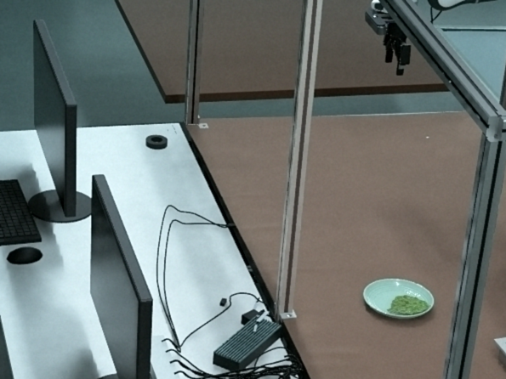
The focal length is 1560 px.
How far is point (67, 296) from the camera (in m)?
4.295
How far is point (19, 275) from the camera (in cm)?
436.4
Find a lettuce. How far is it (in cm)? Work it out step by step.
Position in the image: (398, 302)
Endpoints: (392, 303), (431, 306)
Size in pixels = √((431 - 392)² + (306 - 303)²) = 39 px
Physical size ≈ 11.1 cm
Depth = focal length · physical size / size in pixels = 1560 · 11.1 / 39 = 444.0 cm
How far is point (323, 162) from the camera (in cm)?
511.1
